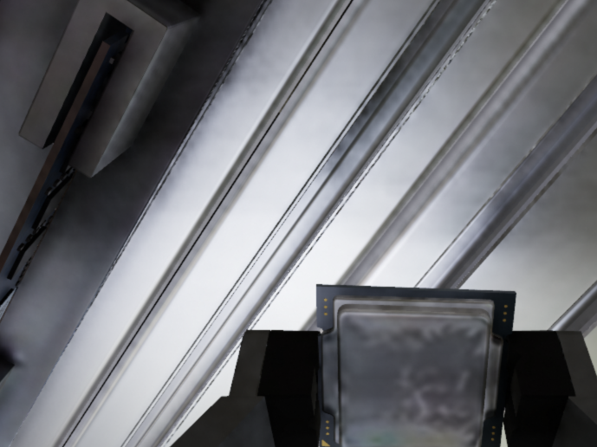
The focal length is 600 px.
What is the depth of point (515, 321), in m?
0.171
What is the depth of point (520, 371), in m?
0.110
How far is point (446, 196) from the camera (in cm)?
15.5
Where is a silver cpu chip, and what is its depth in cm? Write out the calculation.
Location: (445, 340)
Opposite edges: (319, 367), (507, 374)
Size in the image = √((507 - 319)² + (374 - 367)²) = 188 px
Actual size ≈ 3.7 cm
Distance = focal length × actual size / size in the image = 600 × 3.7 / 188 = 11.8 cm
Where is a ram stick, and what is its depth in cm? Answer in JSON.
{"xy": [105, 63], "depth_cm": 10.6}
